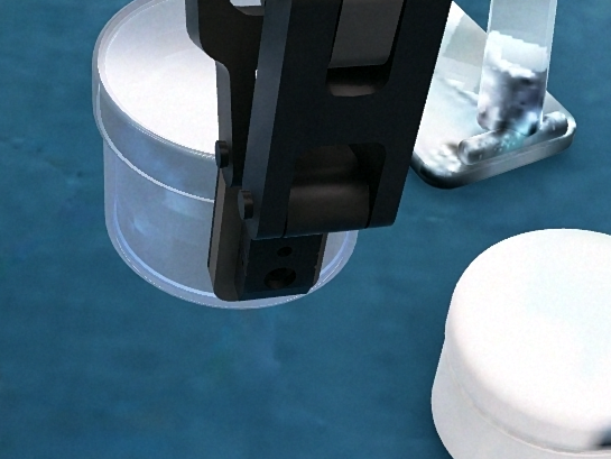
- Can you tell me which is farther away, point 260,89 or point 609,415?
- Point 609,415
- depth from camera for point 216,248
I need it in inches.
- 10.7 in
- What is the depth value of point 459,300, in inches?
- 15.0 in
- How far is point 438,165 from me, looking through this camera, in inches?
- 18.6 in
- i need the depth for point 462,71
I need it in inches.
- 20.2 in
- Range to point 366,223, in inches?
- 9.2 in
